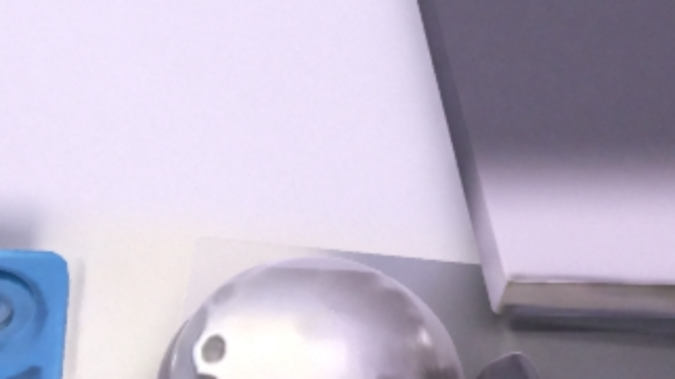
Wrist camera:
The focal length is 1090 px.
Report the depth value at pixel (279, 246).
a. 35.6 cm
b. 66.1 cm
a
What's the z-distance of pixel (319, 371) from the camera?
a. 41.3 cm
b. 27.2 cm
b
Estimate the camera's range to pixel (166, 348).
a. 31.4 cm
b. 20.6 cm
a
